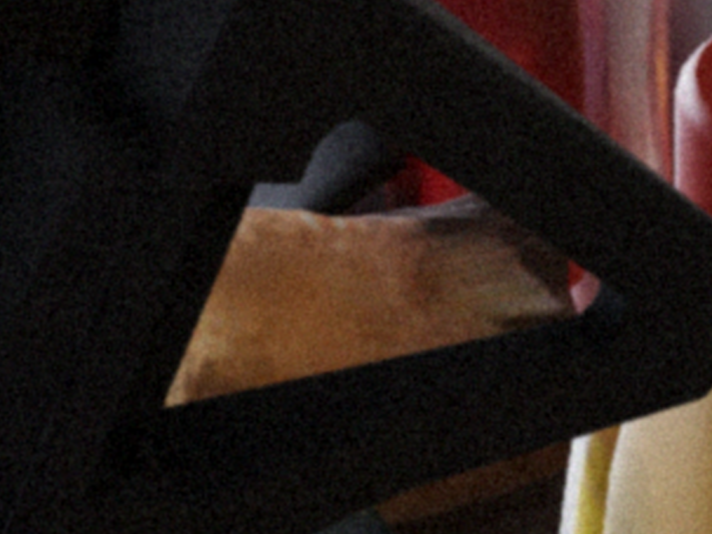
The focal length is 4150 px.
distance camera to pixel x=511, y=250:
839 mm.
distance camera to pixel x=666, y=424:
442 mm.
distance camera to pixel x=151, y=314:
324 mm.
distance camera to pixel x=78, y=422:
326 mm.
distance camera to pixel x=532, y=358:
364 mm.
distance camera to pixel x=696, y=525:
431 mm.
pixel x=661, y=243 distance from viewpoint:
363 mm.
